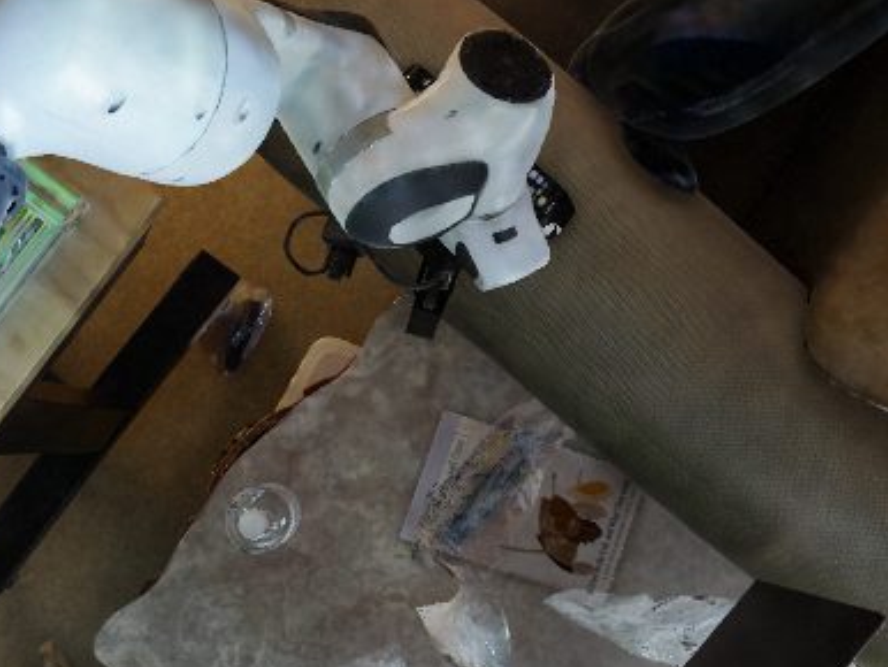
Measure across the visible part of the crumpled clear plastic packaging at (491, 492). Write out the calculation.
Actual size ≈ 9.9 cm
Edges: (453, 469), (531, 516)
Apparent size = √((531 - 453)² + (516 - 469)²) = 91 px
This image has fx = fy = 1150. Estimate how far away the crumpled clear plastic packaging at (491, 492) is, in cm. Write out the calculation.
Depth = focal length · actual size / apparent size = 1150 · 9.9 / 91 = 125.1 cm
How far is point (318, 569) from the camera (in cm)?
126.8
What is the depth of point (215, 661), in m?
1.265
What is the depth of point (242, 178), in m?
1.846
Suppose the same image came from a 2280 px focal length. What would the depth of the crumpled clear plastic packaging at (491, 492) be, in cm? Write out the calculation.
Depth = focal length · actual size / apparent size = 2280 · 9.9 / 91 = 248.0 cm
